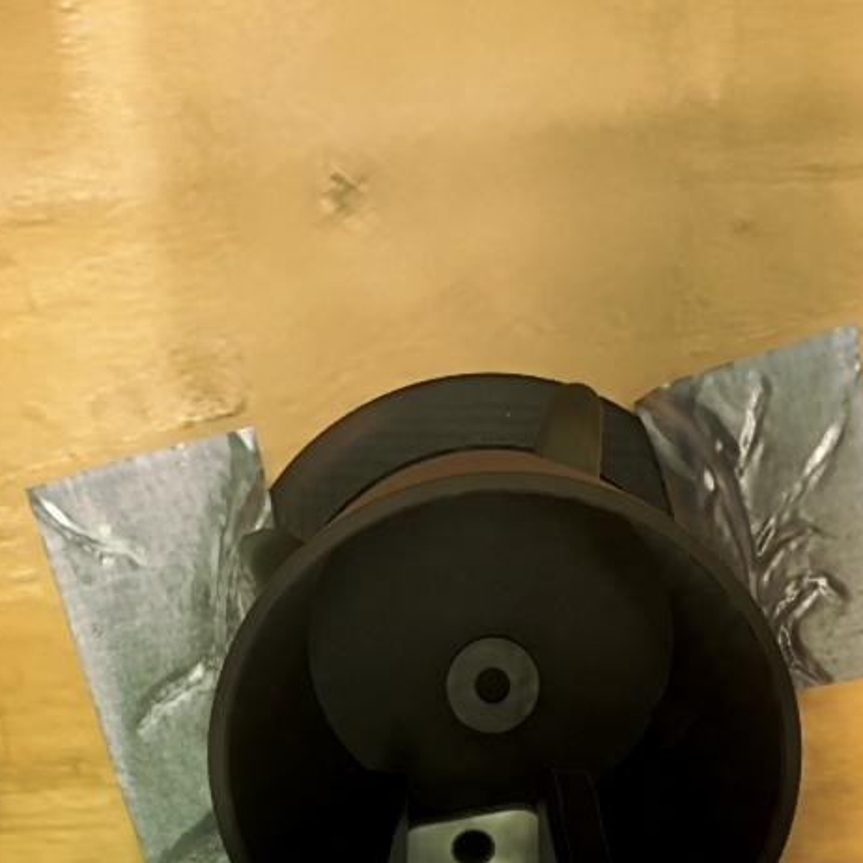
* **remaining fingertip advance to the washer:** 0.046 m
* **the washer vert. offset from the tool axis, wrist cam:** 0.010 m up
